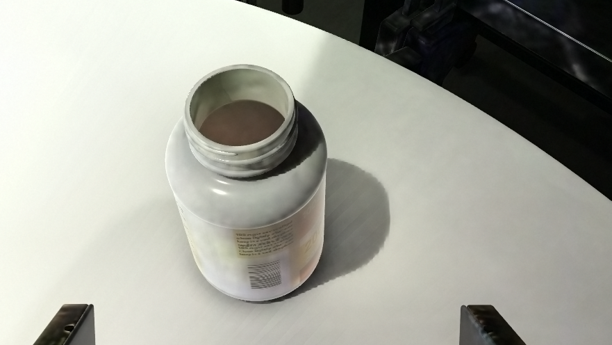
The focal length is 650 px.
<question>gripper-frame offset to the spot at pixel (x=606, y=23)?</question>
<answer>Right by 211 mm, then up by 78 mm, then forward by 246 mm</answer>
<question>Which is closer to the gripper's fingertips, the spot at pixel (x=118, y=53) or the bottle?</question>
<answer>The bottle</answer>
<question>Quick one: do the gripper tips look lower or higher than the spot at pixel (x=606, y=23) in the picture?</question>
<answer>Lower</answer>
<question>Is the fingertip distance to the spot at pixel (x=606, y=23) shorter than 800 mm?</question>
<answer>Yes</answer>
